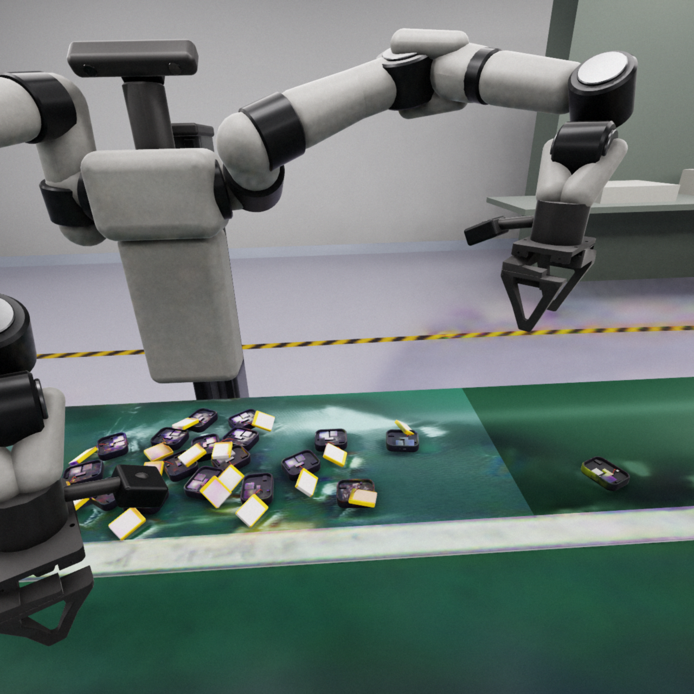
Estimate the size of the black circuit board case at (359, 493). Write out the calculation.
Physical span ≈ 5.3 cm
Edges: (336, 493), (376, 493)
Span in the image = 376 − 336 = 40 px
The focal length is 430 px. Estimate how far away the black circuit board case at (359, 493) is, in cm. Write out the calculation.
Distance from the camera = focal length × physical span ÷ span in the image = 430 × 5.3 ÷ 40 = 57.0 cm
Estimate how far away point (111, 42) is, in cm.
60.7
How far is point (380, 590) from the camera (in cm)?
45.0
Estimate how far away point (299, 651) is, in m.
0.398
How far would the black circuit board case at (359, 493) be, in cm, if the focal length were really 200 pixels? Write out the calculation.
Distance from the camera = focal length × physical span ÷ span in the image = 200 × 5.3 ÷ 40 = 26.5 cm
